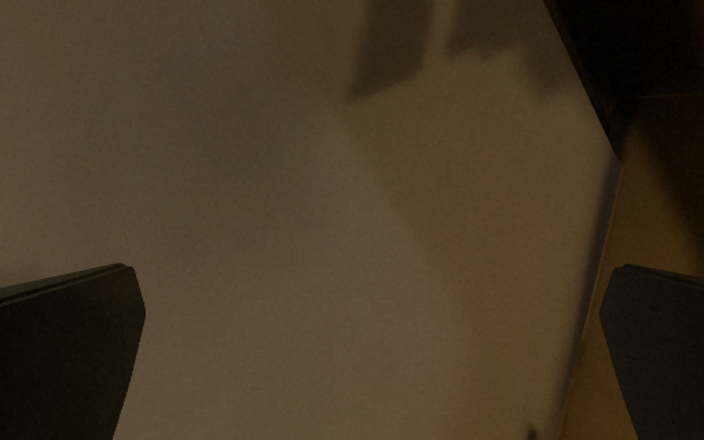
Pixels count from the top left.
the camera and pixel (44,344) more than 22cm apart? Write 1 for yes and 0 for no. 0
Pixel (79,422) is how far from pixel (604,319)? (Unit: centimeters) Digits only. 8
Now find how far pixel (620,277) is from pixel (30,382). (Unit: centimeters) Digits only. 8
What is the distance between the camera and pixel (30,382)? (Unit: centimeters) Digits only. 8
